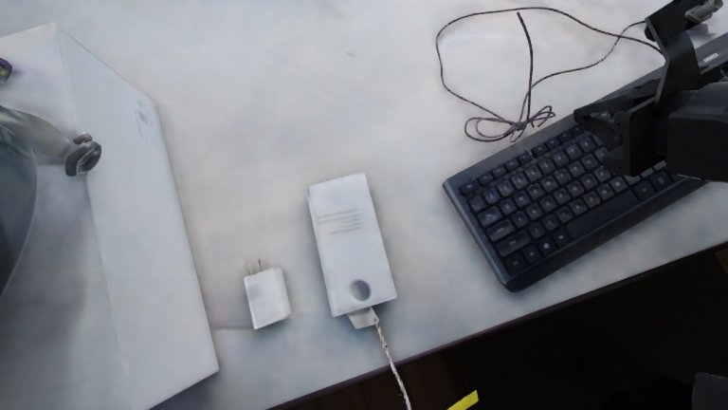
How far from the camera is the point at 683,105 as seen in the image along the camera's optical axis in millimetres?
248

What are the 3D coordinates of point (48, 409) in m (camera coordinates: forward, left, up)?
(0.219, 0.224, -0.145)

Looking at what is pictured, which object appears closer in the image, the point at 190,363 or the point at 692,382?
the point at 190,363

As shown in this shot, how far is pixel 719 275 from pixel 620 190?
57.3 cm

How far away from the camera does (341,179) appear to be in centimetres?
35.1

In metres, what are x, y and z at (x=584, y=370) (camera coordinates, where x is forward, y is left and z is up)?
(0.615, -0.442, -0.331)

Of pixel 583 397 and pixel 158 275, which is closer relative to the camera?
pixel 158 275

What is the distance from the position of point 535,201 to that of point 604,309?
0.470 metres

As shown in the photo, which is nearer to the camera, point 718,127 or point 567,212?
point 718,127

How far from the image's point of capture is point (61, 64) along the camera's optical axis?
26.9cm

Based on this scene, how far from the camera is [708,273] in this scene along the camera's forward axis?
654 millimetres

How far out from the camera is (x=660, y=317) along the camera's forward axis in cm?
63.6

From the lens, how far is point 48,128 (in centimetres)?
20.4

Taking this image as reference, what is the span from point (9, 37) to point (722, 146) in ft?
1.940

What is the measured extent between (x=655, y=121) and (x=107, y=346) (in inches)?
18.98

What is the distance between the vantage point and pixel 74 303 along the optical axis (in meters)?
0.232

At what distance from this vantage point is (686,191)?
36.3 cm
